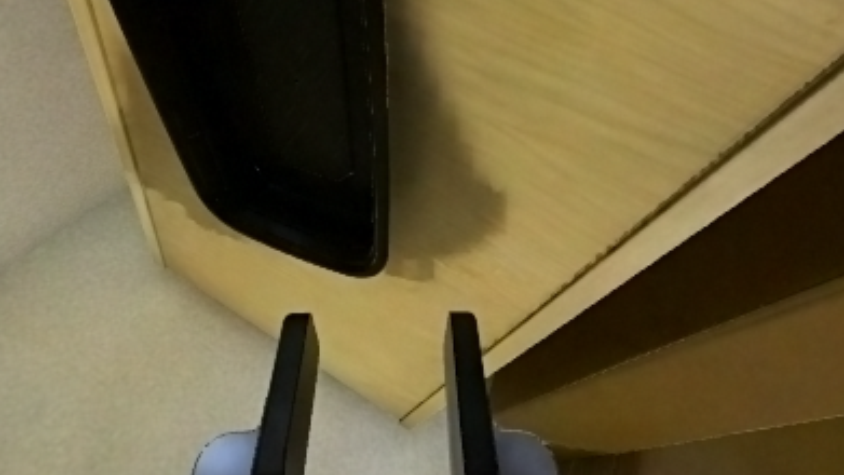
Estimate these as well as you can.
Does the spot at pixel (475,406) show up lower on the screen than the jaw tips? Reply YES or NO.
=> YES
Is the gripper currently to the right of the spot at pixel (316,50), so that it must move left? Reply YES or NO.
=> YES
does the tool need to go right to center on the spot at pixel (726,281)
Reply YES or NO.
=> YES
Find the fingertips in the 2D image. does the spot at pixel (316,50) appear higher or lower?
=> higher
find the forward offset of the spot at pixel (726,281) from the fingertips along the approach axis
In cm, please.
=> 10.5 cm
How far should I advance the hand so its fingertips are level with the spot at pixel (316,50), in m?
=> 0.147 m
